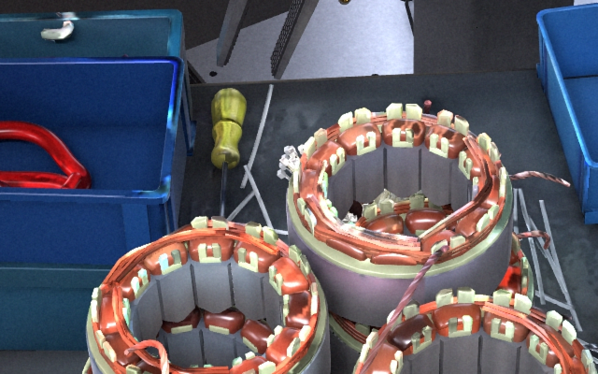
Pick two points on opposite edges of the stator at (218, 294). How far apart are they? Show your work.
Physical size ~ 11.5 cm
Edge pixels: (92, 294), (324, 294)
Size in the image = 324 - 92 = 232 px
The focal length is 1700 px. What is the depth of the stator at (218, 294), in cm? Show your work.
Depth = focal length * physical size / size in the image = 1700 * 11.5 / 232 = 84.3 cm
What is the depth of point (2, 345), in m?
1.19
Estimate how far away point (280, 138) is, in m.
1.34
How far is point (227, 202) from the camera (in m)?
1.29
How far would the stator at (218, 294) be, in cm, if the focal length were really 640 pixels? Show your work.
Depth = focal length * physical size / size in the image = 640 * 11.5 / 232 = 31.7 cm
